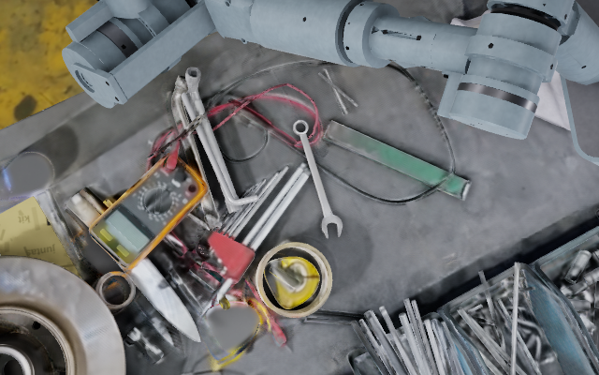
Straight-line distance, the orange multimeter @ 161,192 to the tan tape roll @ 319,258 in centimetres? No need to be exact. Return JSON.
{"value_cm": 21}
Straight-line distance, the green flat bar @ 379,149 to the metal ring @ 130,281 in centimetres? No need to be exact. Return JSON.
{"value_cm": 36}
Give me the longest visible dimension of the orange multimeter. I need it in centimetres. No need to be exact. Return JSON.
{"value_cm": 14}
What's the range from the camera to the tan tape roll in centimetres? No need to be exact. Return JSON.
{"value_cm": 86}
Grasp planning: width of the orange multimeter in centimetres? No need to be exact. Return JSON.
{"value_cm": 7}
